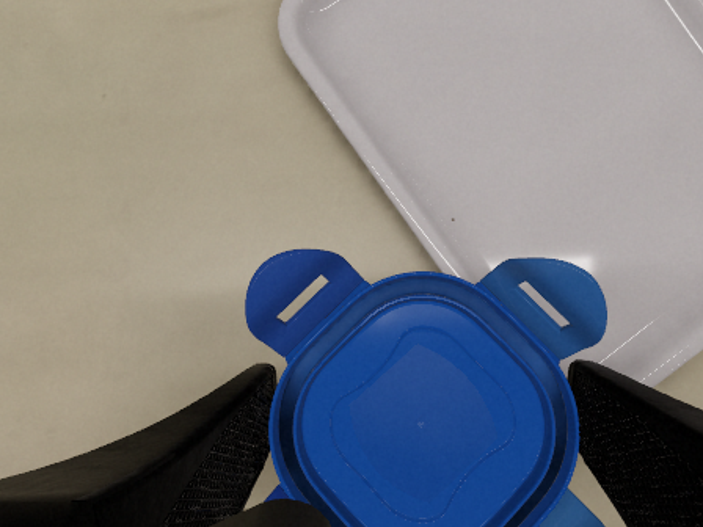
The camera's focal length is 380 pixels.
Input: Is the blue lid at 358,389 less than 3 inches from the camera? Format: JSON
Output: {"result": false}
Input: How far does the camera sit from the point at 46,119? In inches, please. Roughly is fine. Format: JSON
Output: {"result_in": 8}
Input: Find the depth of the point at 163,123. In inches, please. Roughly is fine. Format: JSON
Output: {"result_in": 8}
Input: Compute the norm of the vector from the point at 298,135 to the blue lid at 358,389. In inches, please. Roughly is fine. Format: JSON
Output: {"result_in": 5}
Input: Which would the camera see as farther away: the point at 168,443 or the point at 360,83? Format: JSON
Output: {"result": "point at 360,83"}
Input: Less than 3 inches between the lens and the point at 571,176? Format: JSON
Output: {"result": false}
